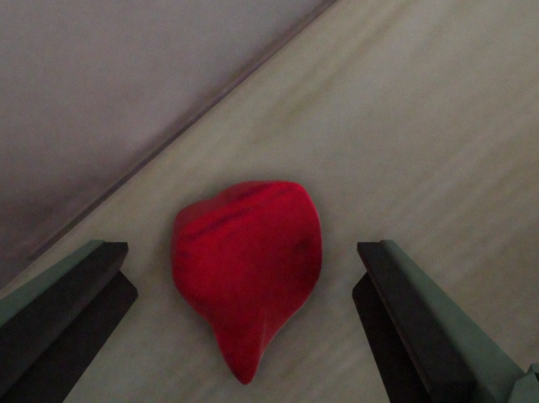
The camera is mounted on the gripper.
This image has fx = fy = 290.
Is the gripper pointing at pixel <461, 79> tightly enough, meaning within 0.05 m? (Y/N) N
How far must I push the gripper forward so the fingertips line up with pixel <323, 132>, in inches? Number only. 1.5
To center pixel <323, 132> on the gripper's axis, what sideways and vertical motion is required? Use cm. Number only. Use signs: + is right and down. (3.2, -4.0)
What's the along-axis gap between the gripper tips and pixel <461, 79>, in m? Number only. 0.051
